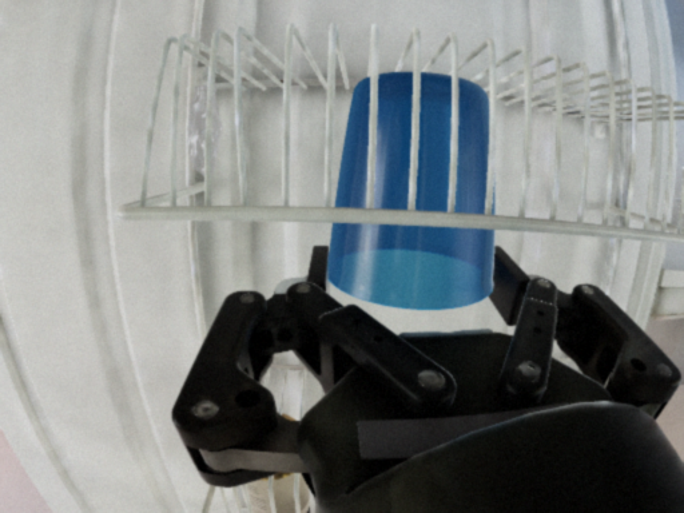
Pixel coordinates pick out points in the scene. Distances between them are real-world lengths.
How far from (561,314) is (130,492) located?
49.1 cm

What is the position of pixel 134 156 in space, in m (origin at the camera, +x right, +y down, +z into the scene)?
(-0.149, -0.072, 0.218)

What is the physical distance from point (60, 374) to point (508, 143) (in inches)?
18.20

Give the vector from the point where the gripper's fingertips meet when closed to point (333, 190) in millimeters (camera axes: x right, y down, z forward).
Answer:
(-37, -43, 55)

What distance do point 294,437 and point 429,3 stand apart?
0.25m

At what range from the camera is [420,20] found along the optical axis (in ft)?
0.65

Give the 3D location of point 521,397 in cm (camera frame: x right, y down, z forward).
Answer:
(4.0, 3.2, 6.9)

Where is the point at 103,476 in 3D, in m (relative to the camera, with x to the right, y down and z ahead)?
(-0.302, 0.279, 0.318)

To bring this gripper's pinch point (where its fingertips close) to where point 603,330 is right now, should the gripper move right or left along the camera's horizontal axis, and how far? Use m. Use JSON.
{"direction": "right", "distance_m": 0.059}

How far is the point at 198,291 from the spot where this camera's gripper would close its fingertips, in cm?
13.3

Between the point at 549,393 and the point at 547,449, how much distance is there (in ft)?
0.16

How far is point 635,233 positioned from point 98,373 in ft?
1.33

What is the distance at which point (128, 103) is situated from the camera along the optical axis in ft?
0.68

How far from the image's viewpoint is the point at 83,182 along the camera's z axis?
0.23 metres

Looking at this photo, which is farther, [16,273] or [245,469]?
[16,273]

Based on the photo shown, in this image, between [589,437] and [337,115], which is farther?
[337,115]

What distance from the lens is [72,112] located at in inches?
8.34

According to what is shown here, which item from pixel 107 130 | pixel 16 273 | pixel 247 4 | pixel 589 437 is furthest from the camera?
pixel 16 273

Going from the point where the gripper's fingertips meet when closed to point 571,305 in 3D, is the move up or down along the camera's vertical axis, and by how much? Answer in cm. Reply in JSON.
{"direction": "down", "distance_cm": 1.9}

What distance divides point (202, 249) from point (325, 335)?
0.17m

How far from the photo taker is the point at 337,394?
78 millimetres

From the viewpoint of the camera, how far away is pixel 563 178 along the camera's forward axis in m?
0.22

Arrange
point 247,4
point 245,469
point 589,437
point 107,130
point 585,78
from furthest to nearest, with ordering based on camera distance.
point 107,130 > point 247,4 > point 585,78 > point 245,469 > point 589,437

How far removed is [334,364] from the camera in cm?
10.0

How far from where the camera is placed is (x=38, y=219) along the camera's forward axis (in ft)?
0.77

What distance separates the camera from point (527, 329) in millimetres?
88

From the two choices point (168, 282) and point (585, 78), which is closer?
point (585, 78)
